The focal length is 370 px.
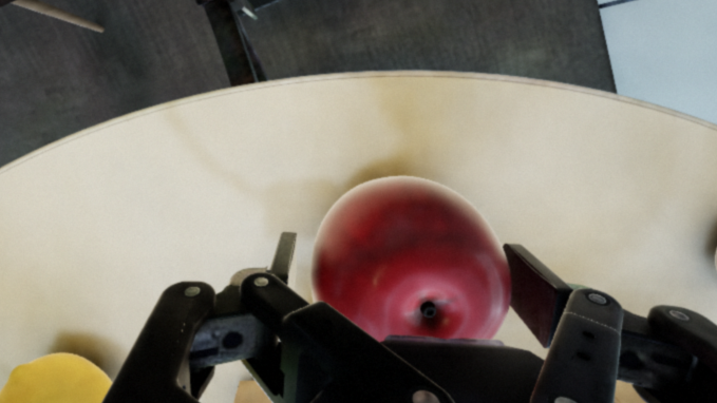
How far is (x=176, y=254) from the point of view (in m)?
0.192

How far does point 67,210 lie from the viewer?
17.9 centimetres

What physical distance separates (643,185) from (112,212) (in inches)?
10.65

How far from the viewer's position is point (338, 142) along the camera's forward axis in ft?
0.590

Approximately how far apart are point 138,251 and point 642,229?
0.264 m

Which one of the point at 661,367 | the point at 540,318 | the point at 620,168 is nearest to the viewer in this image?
the point at 661,367

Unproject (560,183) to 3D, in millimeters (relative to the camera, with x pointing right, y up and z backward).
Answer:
(100, 11, -197)

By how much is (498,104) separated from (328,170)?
0.288ft

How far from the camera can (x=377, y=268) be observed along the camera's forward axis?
121 millimetres

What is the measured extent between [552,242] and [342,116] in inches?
5.08

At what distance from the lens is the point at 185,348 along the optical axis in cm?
8.5

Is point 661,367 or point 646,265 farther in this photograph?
point 646,265

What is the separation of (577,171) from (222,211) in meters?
0.180

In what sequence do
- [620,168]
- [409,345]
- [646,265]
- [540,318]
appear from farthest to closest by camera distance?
[646,265] → [620,168] → [540,318] → [409,345]

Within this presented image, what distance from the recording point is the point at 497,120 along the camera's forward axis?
18.3 cm

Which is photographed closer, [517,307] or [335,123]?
[517,307]

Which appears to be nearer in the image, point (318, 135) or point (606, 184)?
point (318, 135)

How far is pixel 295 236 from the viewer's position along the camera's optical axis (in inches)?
5.83

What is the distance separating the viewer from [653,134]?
193 millimetres

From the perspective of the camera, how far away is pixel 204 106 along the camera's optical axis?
0.167 metres

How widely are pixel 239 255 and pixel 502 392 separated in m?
0.145

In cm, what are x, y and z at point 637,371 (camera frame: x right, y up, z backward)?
(7.7, -4.6, -11.9)

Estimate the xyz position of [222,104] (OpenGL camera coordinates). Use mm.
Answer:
(-66, 47, -168)
